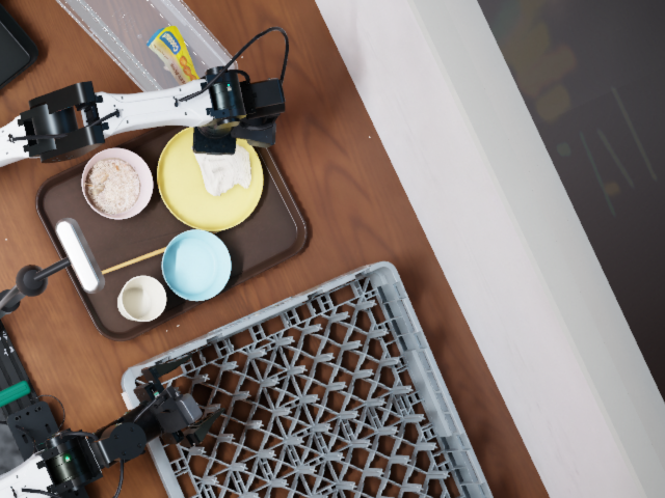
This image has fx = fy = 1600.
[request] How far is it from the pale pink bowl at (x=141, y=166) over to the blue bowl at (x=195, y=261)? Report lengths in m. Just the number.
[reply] 0.2
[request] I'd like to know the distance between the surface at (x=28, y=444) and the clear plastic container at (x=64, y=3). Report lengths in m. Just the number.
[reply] 0.7
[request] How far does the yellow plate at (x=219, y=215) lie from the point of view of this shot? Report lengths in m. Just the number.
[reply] 2.7
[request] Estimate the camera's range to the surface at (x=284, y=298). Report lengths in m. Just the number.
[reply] 2.8
